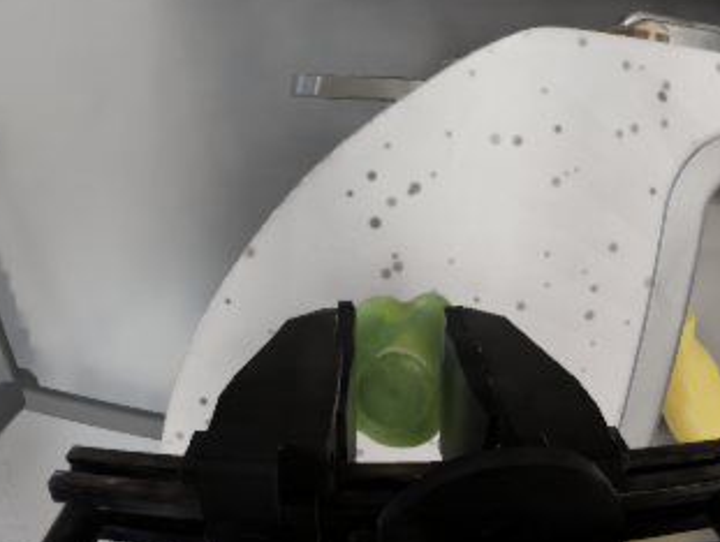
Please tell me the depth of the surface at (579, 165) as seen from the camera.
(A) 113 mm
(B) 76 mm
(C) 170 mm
C
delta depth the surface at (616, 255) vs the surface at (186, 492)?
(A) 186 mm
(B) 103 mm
B
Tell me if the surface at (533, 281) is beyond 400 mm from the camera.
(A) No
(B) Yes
A
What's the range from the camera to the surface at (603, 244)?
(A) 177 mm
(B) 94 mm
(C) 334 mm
A
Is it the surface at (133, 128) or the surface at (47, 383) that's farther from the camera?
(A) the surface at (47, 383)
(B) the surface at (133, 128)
A
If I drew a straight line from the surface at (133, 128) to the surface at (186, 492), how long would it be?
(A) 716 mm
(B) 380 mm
A
